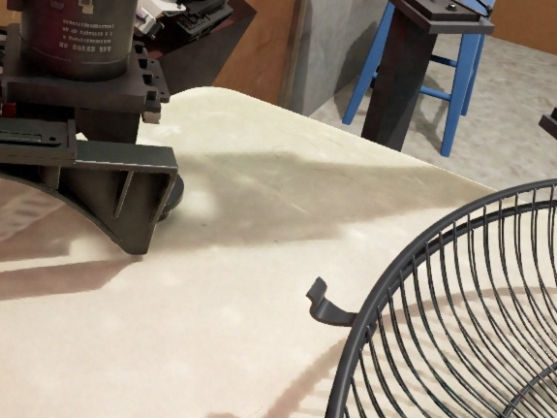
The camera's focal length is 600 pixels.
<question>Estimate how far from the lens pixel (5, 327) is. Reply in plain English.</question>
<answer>Looks like 1 foot.</answer>
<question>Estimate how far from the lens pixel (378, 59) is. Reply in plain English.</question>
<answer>Looks like 6 feet.</answer>
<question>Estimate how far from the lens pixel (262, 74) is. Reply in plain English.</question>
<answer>Looks like 5 feet.</answer>
